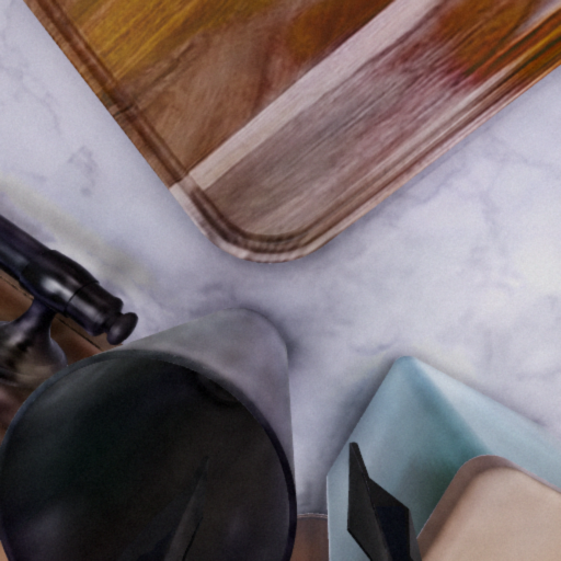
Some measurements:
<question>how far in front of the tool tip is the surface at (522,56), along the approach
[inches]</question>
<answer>4.9</answer>
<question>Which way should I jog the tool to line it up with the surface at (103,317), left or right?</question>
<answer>left</answer>
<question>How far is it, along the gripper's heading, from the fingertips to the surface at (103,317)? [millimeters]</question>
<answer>74</answer>
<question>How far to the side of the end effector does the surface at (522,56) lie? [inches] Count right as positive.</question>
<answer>5.6</answer>
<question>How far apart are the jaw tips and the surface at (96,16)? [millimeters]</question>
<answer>284</answer>
